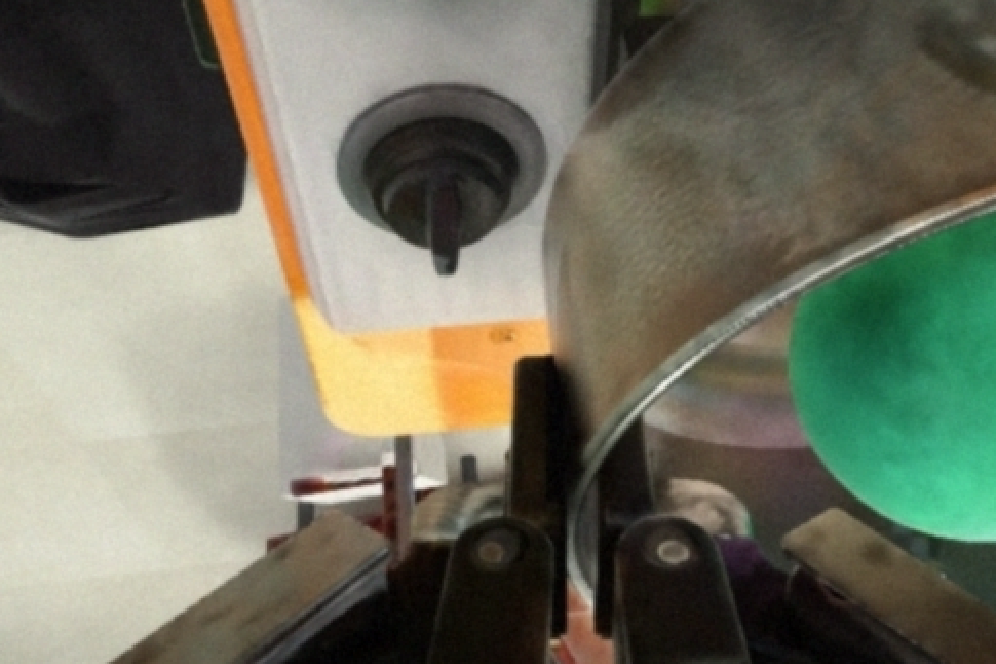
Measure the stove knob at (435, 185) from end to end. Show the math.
Physical size ≈ 3.3 cm
Edge pixels: (394, 229), (491, 127)
Apparent size = sqrt((491 - 394)^2 + (229 - 127)^2) = 141 px
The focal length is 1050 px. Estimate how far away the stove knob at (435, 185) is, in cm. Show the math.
Distance = focal length * physical size / apparent size = 1050 * 3.3 / 141 = 24.6 cm
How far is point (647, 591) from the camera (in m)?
0.11
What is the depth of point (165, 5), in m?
0.78
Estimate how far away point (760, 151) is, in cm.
11.9
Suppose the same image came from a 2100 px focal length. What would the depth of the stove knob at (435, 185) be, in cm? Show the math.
Distance = focal length * physical size / apparent size = 2100 * 3.3 / 141 = 49.1 cm
